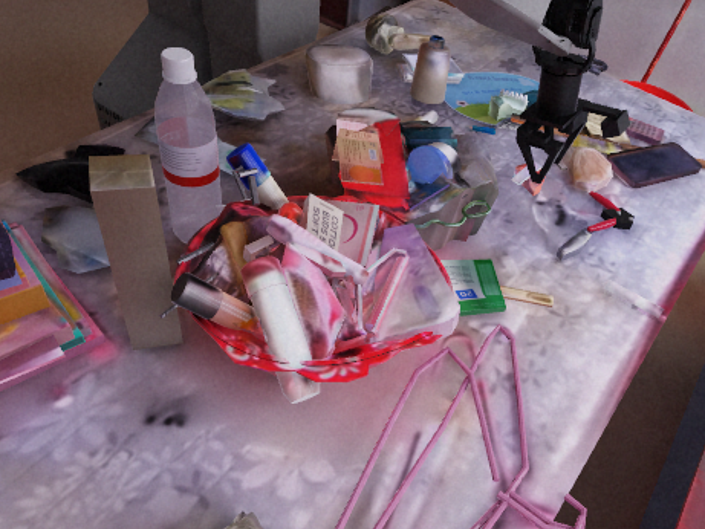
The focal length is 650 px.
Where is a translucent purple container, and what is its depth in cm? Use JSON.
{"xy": [430, 297], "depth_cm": 69.8}
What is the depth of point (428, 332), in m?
0.675
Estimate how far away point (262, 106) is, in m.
1.012
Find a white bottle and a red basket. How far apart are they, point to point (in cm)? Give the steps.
White bottle: at (285, 335), depth ≈ 62.5 cm
Red basket: at (259, 355), depth ≈ 62.0 cm
Gap in the image plane ≈ 3.1 cm
Depth gap = 62.5 − 62.0 = 0.5 cm
Straight-line distance = √(gap in the image plane² + depth gap²) = √(3.1² + 0.5²) = 3.1 cm
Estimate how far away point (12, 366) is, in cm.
59.9
